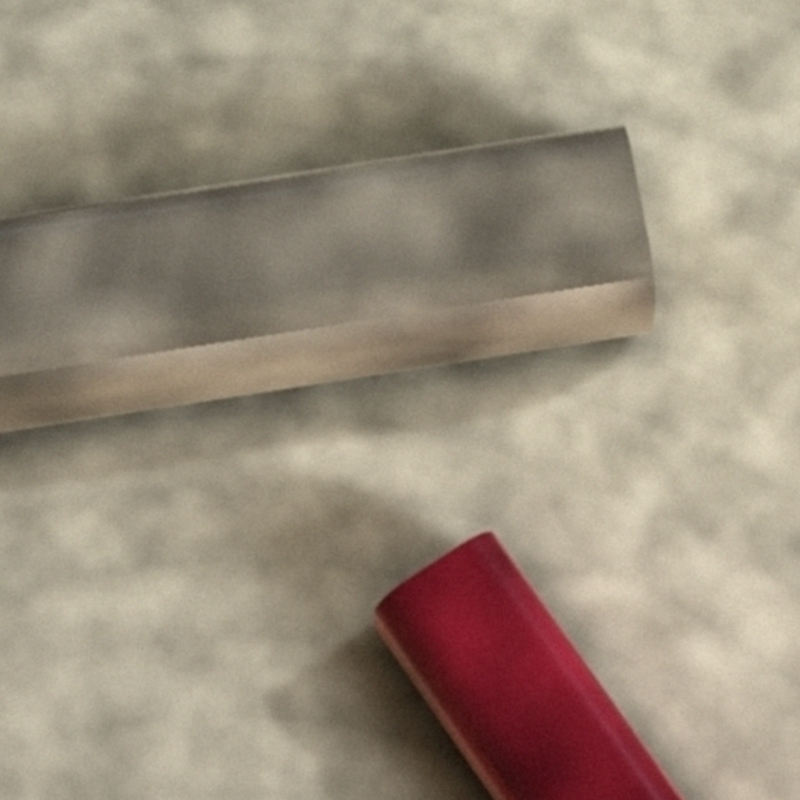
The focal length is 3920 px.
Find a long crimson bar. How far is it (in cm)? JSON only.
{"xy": [435, 617], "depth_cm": 47.0}
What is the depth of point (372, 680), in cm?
48.4
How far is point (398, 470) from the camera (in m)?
0.495
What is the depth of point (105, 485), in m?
0.495
